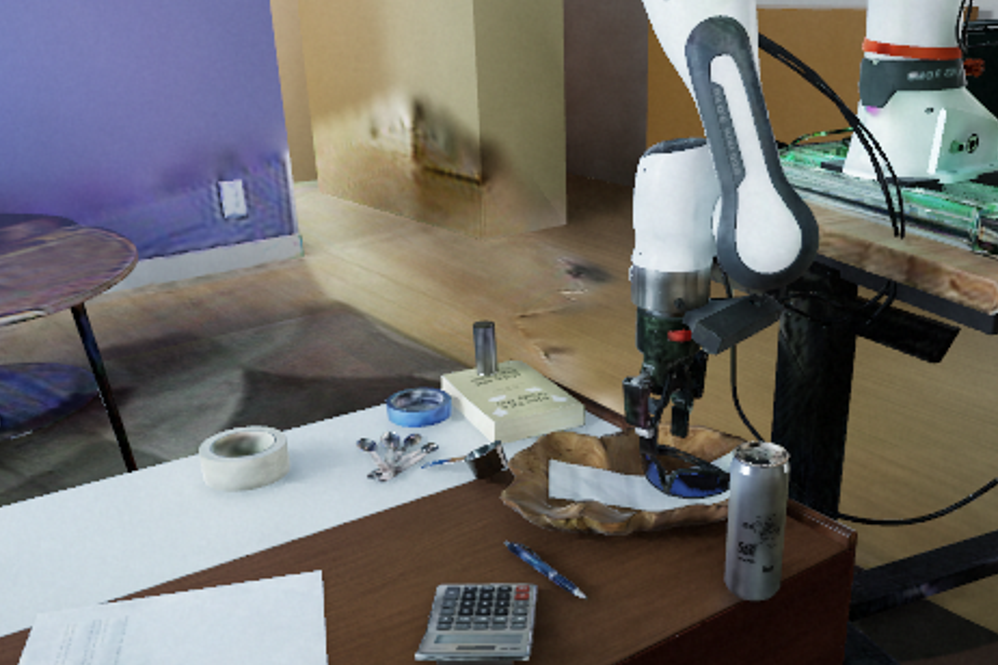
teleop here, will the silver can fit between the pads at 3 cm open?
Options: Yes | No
No
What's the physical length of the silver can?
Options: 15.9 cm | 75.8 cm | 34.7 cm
15.9 cm
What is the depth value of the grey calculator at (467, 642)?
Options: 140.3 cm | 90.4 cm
90.4 cm
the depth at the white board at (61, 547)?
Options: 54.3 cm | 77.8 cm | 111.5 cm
111.5 cm
